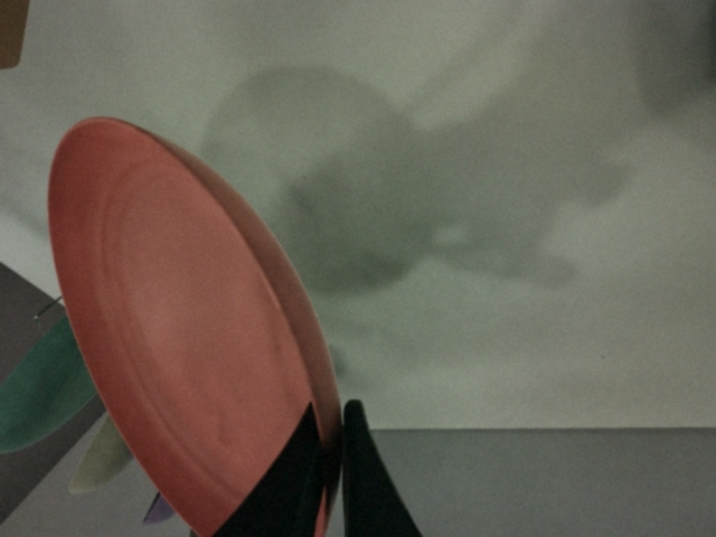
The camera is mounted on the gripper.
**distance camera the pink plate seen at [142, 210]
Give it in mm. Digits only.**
151

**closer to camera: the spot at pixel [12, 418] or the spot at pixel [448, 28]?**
spot at pixel [448, 28]

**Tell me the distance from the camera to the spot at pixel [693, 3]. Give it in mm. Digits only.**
123

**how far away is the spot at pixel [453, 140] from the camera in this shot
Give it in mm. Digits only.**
182

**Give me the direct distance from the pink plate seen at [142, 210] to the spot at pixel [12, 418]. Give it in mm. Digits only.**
234

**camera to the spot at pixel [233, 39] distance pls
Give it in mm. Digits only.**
182

